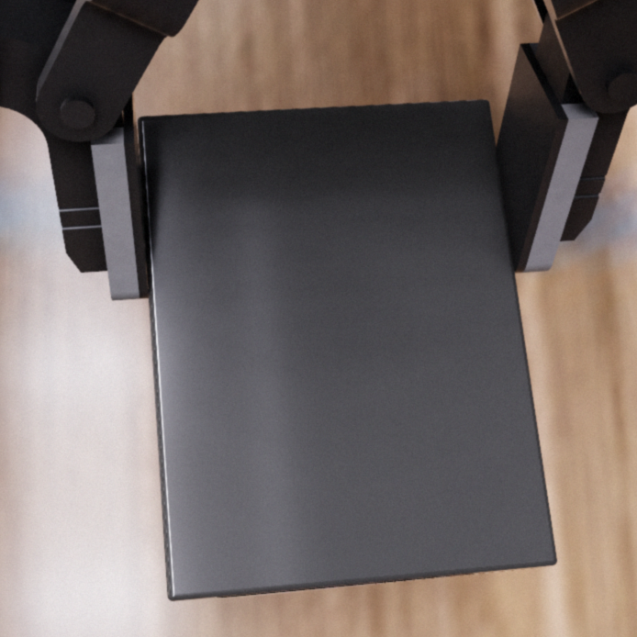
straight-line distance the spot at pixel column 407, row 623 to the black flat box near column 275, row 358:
12 cm
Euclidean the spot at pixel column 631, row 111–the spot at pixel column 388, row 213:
15 cm
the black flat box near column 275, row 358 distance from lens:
18 cm
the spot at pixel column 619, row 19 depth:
15 cm
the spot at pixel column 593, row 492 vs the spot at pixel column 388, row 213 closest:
The spot at pixel column 388, row 213
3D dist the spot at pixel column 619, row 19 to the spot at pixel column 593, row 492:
16 cm
